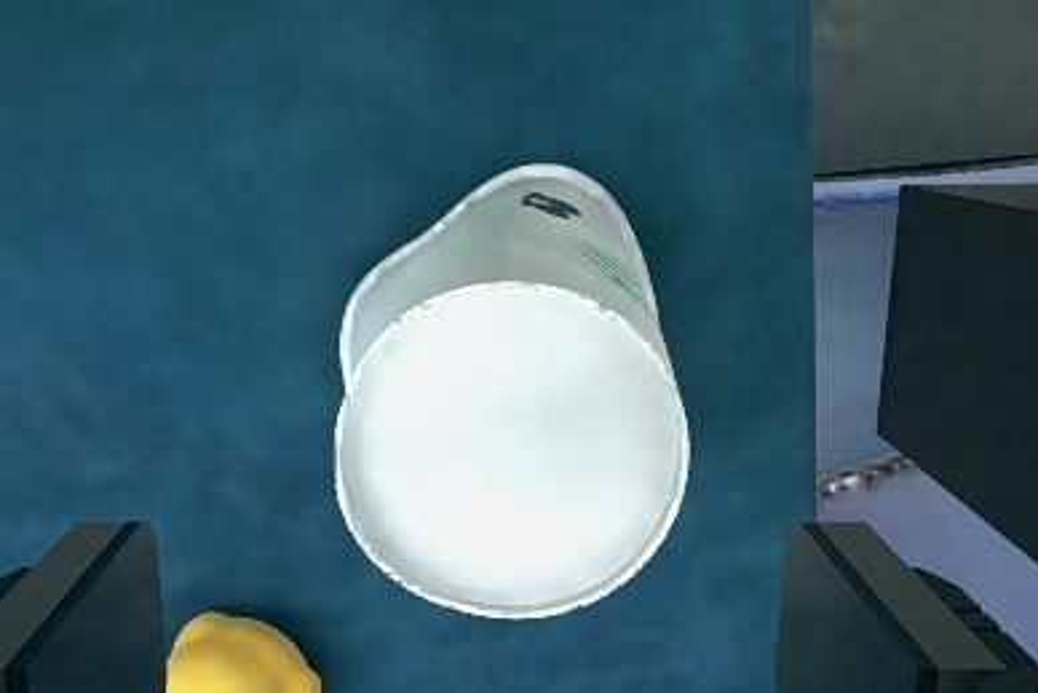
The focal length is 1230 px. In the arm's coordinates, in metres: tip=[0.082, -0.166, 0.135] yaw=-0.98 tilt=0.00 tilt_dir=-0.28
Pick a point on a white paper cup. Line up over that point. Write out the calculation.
White paper cup: pixel (539, 303)
Spot straight below the gripper: (469, 454)
Error right in the picture ~ 0.009 m
Error up in the picture ~ 0.023 m
Picture right, in the arm's axes = (cos(yaw), sin(yaw)) = (cos(-0.98), sin(-0.98)) = (0.557, -0.830)
Picture up, in the arm's axes = (-sin(yaw), cos(yaw)) = (0.830, 0.557)
Move = error right * picture right + error up * picture up = 0.009 * (0.557, -0.830) + 0.023 * (0.830, 0.557) = (0.024, 0.005) m
Target = tip + move = (0.082, -0.166) + (0.024, 0.005) = (0.106, -0.161) m
Distance to move = sqrt(0.024**2 + 0.005**2) = 0.025 m
Lined up already (within 0.02 m)? 0.025 >= 0.02, so no
